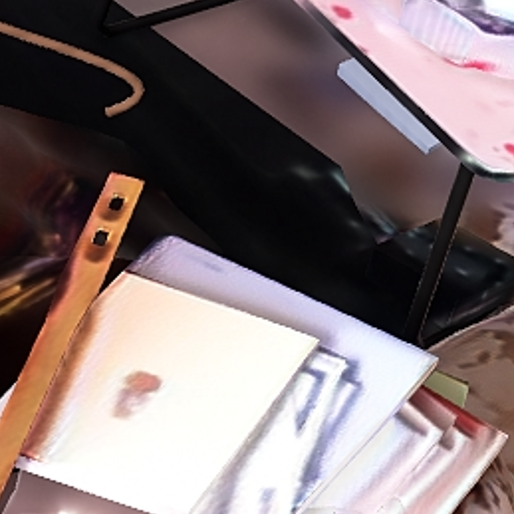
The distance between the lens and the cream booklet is nine hundred forty-seven millimetres.
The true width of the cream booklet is one hundred forty millimetres.
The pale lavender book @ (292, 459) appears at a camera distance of nine hundred sixty-two millimetres.
